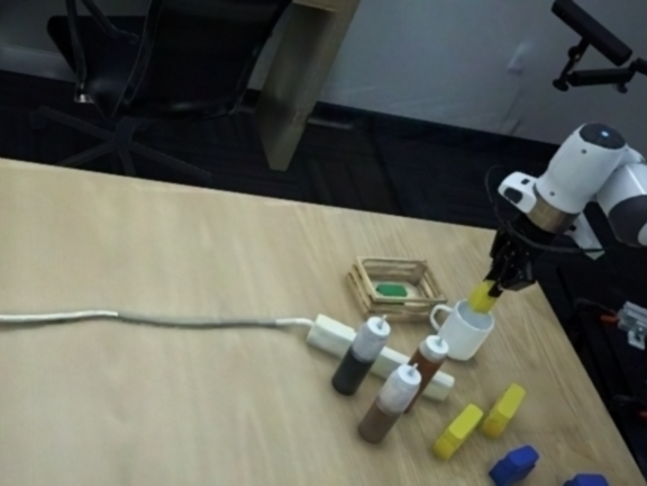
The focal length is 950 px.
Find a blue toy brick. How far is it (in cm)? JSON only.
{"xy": [520, 462], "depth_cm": 154.0}
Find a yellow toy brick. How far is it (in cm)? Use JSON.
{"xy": [509, 408], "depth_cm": 162.8}
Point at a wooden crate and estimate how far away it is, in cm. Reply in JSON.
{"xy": [418, 309], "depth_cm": 179.2}
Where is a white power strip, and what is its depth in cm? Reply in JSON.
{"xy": [338, 333], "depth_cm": 164.3}
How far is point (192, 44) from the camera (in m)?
2.444
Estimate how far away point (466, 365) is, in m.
1.770
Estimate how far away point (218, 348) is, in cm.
159.5
